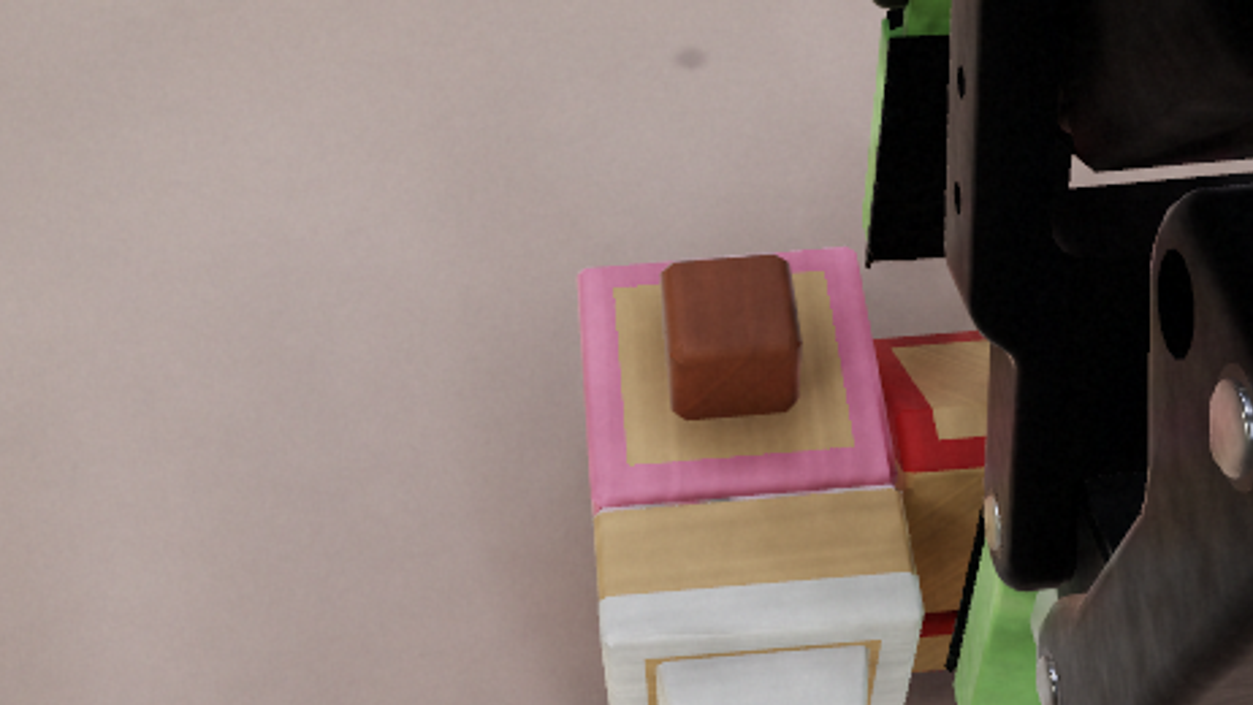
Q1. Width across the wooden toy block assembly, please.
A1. Somewhere near 3.1 cm.

